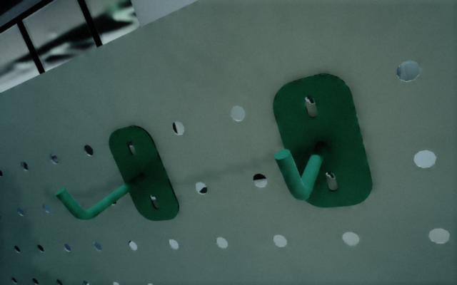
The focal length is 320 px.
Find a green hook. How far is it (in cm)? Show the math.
Pixel: (341, 152)
Edge pixels: (301, 78), (332, 207)
Apparent size = sqrt((332 - 301)**2 + (207 - 78)**2) = 133 px
True size ~ 4.4 cm
Distance from the camera = focal length * true size / apparent size = 320 * 4.4 / 133 = 10.6 cm
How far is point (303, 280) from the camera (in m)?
0.125
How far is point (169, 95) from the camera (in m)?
0.118
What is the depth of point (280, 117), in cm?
10.3
